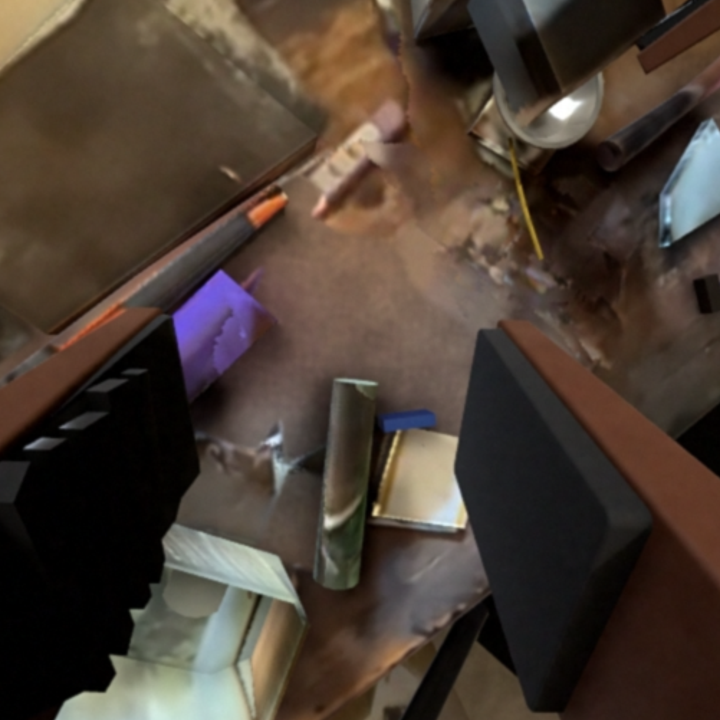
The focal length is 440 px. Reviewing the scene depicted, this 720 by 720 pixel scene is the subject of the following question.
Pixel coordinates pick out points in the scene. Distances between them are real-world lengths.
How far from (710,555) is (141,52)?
6.36 inches

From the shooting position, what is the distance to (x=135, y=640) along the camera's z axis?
0.143 meters

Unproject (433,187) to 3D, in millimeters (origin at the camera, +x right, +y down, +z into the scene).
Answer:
(25, -59, 155)

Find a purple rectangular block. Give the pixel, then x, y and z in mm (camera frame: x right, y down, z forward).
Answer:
(229, 322), at (-40, -11, 136)

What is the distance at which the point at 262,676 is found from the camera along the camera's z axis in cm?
13.7

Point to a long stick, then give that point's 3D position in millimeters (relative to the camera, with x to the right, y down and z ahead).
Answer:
(630, 141), at (92, -74, 154)

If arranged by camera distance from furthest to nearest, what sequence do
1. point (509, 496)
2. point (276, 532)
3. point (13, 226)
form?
point (276, 532) → point (13, 226) → point (509, 496)

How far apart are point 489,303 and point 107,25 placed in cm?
14.2

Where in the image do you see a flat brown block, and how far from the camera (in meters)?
[65,144], 0.124 meters

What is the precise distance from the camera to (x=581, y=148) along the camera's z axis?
6.44 inches

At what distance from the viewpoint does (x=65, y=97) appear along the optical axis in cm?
12.3

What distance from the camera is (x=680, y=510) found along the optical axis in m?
0.029

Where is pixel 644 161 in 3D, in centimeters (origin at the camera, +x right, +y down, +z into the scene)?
(10.6, -7.3, 16.8)

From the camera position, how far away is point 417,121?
15.3cm

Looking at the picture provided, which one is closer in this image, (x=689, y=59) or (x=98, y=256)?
(x=98, y=256)

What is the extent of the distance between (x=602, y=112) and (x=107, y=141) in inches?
6.54

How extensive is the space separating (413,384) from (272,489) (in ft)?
0.203

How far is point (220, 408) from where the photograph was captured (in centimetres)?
14.7

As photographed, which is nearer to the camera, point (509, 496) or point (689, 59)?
point (509, 496)

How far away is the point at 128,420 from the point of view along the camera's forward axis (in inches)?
1.72
